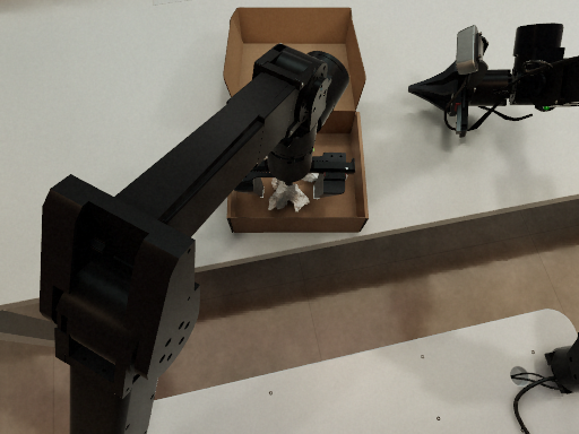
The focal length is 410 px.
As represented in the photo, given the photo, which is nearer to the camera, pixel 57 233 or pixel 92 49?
pixel 57 233

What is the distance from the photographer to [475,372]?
0.58 m

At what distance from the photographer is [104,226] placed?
238 mm

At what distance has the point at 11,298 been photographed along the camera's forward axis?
611mm

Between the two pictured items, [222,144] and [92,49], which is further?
[92,49]

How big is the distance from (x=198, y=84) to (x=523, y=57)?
0.54m

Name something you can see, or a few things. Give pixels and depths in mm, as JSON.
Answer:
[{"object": "crumpled white paper", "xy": [279, 202], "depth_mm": 661}]

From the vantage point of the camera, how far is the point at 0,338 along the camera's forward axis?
94.5 centimetres

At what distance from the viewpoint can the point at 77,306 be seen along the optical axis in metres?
0.26

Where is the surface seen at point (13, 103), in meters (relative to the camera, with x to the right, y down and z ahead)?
(-0.491, -0.202, 0.734)

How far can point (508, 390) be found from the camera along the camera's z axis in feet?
1.88

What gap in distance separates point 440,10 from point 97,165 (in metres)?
0.72

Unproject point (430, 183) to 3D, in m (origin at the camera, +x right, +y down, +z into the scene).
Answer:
(0.235, -0.056, 0.689)

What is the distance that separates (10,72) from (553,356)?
100.3 centimetres

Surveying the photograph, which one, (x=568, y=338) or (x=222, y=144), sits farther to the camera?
(x=568, y=338)

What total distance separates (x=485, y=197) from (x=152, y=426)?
0.61 metres

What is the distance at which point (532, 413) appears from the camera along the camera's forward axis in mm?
563

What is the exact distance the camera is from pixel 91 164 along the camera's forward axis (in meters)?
0.69
